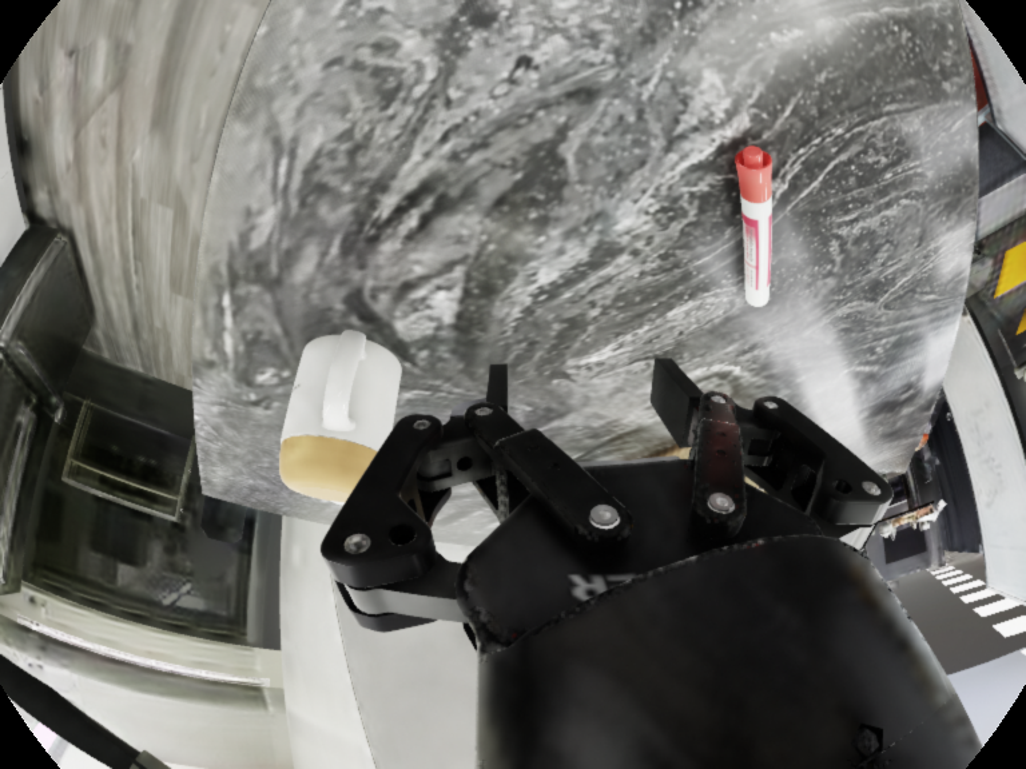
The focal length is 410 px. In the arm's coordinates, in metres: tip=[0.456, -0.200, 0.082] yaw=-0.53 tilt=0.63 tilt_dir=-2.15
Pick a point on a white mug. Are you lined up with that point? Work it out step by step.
White mug: at (314, 445)
Going straight down, the gripper lands at: (563, 235)
Offset right in the image: about -0.164 m
Offset up in the image: about -0.089 m
Image right, in the arm's axes = (cos(yaw), sin(yaw)) = (cos(-0.53), sin(-0.53)) = (0.863, -0.506)
Image up, in the arm's axes = (-sin(yaw), cos(yaw)) = (0.506, 0.863)
Move = offset right * image right + offset up * image up = -0.164 * (0.863, -0.506) + (-0.089) * (0.506, 0.863) = (-0.187, 0.006) m
New position = tip + move = (0.456, -0.200) + (-0.187, 0.006) = (0.269, -0.194) m
Distance to move = sqrt((-0.187)^2 + 0.006^2) = 0.187 m
Lined up (within 0.02 m)? 0.187 >= 0.02, so no
